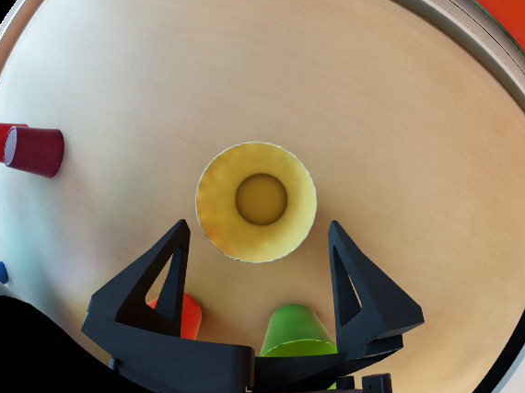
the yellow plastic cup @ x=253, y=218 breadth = 78 millimeters.
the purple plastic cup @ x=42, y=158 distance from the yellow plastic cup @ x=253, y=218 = 298 millimeters.
